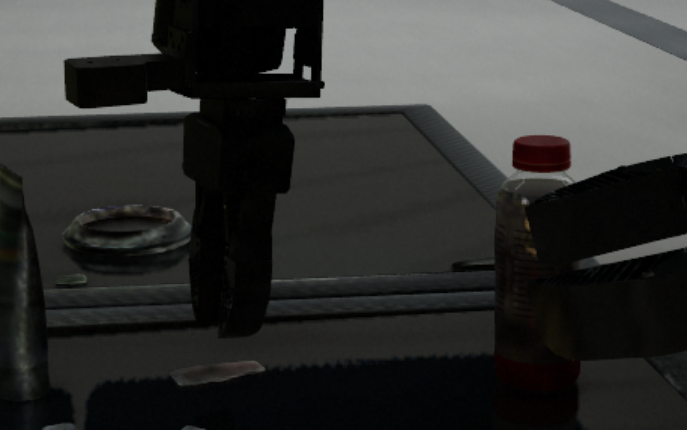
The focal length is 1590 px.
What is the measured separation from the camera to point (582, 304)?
0.53 m

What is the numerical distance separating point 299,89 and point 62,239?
473 millimetres

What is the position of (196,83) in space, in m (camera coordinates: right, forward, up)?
(-0.099, 1.061, 0.088)

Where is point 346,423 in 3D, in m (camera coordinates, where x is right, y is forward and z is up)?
(0.002, 1.062, -0.138)

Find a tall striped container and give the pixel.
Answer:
(20, 305)

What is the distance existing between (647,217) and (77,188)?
1.12 m

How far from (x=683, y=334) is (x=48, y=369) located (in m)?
0.72

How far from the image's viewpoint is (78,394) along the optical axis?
1112 mm

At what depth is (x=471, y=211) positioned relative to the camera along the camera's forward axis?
158.6 centimetres

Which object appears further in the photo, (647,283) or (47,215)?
(47,215)

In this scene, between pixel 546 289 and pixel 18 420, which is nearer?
pixel 546 289

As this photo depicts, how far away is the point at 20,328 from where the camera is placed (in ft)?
3.56

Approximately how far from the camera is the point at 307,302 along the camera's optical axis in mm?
1298

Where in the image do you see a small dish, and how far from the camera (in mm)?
(146,235), 1441 mm

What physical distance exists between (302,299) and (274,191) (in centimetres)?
24.4

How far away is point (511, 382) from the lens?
43.94 inches

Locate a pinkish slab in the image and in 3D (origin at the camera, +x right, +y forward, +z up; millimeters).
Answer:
(217, 373), at (-91, 1142, -114)

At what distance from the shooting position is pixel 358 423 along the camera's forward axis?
3.485 ft

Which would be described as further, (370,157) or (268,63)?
(370,157)

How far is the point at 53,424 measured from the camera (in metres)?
1.06
